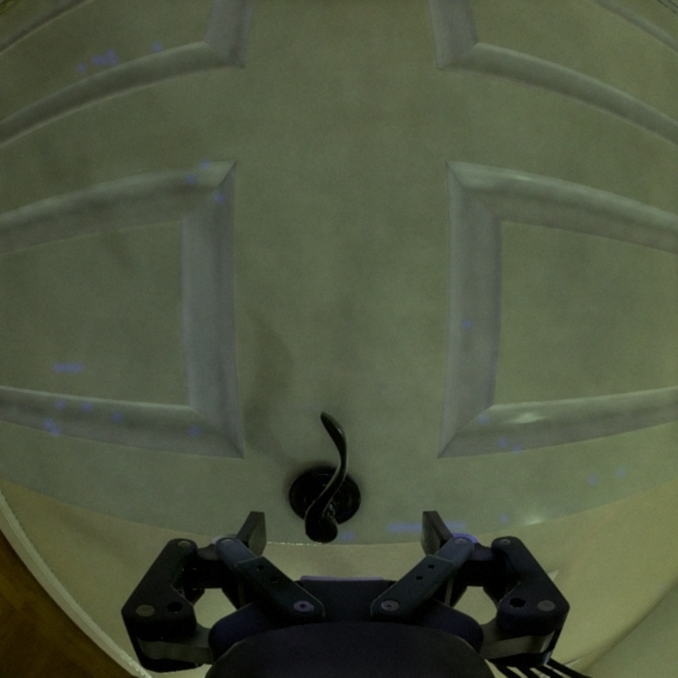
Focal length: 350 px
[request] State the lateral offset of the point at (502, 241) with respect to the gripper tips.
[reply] Right by 13.4 cm.
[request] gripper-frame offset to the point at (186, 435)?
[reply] Left by 14.5 cm; up by 2.2 cm; forward by 11.0 cm.
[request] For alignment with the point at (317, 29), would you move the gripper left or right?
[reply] Left.
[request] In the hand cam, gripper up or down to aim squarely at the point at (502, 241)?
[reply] Up.
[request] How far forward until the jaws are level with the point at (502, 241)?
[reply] Around 6.4 cm.
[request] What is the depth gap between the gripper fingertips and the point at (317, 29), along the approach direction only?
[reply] Around 1.8 cm.
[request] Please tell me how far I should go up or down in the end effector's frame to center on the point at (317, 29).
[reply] Up by 39.2 cm.
